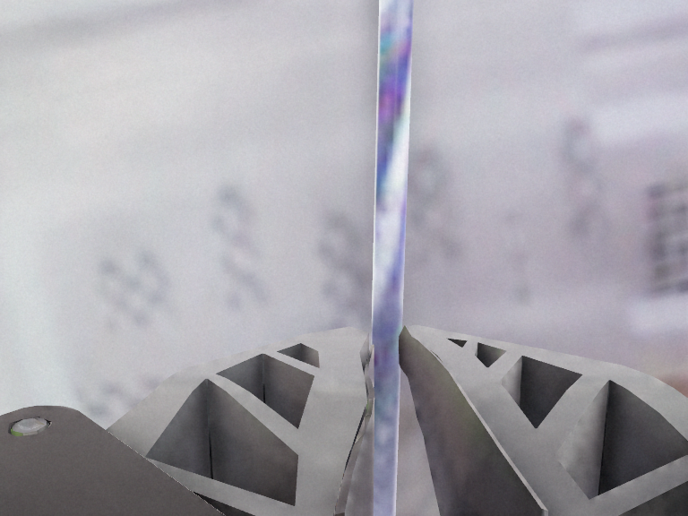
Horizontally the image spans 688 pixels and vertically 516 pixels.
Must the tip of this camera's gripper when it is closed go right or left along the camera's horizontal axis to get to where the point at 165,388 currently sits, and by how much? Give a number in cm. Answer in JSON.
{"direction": "left", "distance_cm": 2.5}

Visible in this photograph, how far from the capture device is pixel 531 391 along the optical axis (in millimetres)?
91

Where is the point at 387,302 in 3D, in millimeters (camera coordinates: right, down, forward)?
(7, 7, 113)

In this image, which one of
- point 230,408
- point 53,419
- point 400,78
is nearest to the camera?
point 53,419

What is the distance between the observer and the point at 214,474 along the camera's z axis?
3.22 inches

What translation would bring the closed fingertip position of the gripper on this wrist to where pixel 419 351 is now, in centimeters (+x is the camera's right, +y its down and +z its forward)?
(0.3, -0.3, -2.0)

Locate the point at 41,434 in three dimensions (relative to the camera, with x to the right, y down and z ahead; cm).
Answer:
(-2.1, 1.2, 5.2)

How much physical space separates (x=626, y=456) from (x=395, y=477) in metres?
0.05

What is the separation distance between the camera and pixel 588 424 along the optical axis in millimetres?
73

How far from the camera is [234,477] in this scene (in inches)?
3.02

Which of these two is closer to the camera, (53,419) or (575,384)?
(53,419)

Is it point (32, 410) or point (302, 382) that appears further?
point (302, 382)

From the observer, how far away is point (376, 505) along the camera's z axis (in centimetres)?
12.3

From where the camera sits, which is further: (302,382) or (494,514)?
(302,382)

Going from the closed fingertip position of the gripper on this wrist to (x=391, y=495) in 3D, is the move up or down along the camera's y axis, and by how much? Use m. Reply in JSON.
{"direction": "down", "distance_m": 0.024}

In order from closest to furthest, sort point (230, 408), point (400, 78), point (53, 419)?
point (53, 419) → point (230, 408) → point (400, 78)

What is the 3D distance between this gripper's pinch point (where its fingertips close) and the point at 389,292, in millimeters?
12

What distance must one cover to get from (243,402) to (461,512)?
0.077 ft

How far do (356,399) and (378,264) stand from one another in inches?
1.62

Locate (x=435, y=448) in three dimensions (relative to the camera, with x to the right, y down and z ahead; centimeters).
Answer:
(1.1, 2.2, 8.8)

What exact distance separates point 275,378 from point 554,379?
3.3 centimetres

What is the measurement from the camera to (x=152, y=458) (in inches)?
2.56

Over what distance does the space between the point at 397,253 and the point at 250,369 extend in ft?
0.10

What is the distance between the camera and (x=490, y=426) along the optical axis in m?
0.07

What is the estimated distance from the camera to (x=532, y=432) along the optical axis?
0.07 meters

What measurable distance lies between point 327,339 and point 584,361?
35 mm

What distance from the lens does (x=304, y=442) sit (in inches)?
2.58
